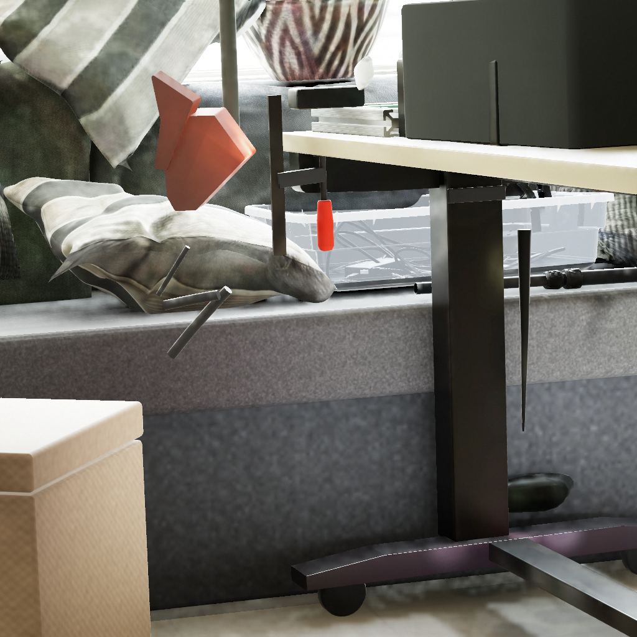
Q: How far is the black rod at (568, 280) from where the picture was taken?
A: Estimated at 3.42 metres.
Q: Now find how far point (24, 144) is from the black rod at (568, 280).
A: ~1.01 metres
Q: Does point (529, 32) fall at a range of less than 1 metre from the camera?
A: nope
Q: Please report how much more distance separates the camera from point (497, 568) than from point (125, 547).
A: Just about 0.69 metres.
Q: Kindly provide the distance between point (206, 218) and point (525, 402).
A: Around 0.59 metres, point to point.
